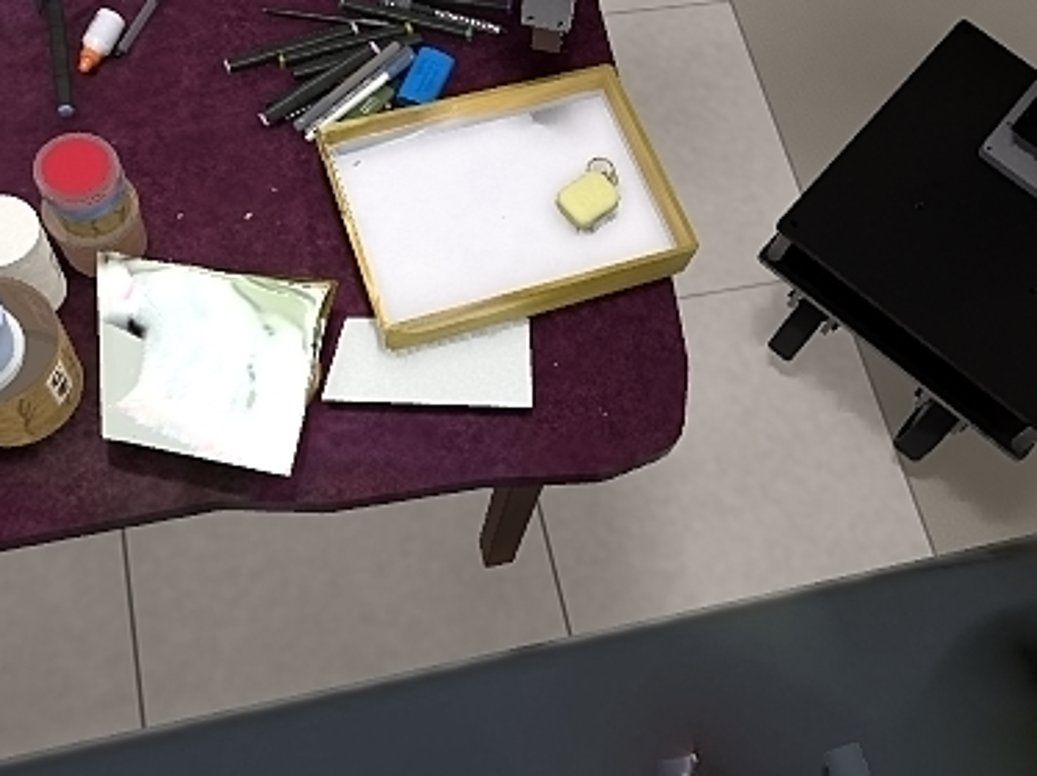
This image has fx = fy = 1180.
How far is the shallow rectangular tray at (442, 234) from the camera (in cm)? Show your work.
Physical size ~ 31.1 cm
Edge pixels: (349, 240), (656, 160)
Size in the image = sqrt((656 - 349)**2 + (240 - 160)**2) = 317 px
Depth = focal length * physical size / size in the image = 1180 * 31.1 / 317 = 115.8 cm
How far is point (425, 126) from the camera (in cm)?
117.3
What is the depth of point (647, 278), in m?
1.154
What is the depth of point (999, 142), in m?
1.737
